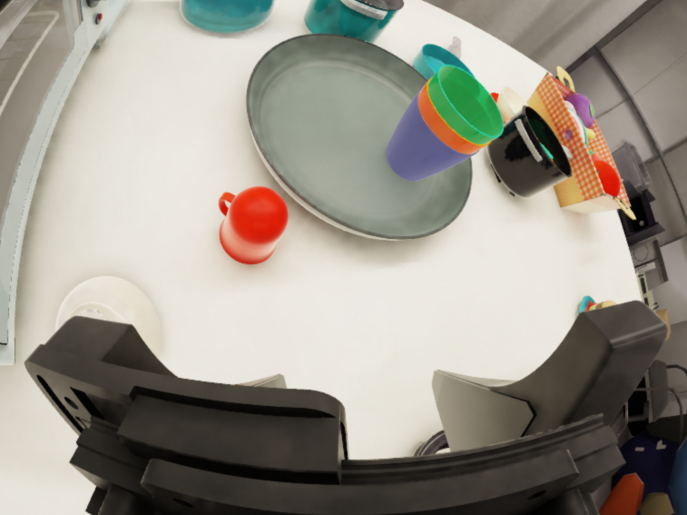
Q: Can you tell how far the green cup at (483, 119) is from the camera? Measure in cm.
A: 26.6 cm
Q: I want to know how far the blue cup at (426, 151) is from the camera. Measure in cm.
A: 26.0 cm
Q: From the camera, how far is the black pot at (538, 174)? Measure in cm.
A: 34.5 cm
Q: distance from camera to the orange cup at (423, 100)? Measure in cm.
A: 23.6 cm
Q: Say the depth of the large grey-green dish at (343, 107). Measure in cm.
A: 31.4 cm
